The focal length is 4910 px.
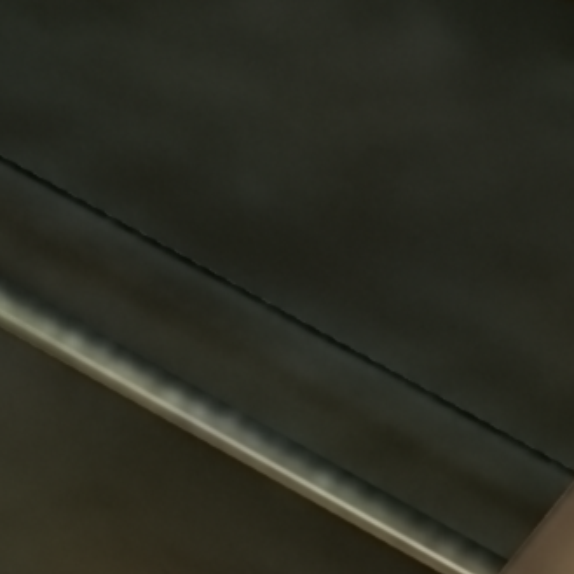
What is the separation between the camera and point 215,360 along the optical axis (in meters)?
1.47

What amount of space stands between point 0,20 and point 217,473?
20.9 cm

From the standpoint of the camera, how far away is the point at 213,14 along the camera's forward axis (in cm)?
131.2

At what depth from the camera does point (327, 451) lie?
1476 mm

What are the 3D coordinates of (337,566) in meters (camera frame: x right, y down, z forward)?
(0.016, 0.087, 1.534)

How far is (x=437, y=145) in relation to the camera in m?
1.30

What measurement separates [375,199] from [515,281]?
0.146ft

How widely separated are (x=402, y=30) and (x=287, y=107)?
7.3 cm

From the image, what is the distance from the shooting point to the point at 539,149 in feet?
4.17

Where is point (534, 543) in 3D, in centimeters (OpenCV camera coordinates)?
(5.0, 5.2, 98.6)

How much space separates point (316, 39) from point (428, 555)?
189mm

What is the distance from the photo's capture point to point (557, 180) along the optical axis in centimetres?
127.8

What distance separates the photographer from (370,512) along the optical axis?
4.645 ft

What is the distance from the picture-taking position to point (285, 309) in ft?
4.66

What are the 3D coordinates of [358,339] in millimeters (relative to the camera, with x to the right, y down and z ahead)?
(21, 15, 1409)

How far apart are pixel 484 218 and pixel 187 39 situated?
9.5 centimetres

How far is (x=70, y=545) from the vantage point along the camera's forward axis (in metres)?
1.64

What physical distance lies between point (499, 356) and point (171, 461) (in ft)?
0.66
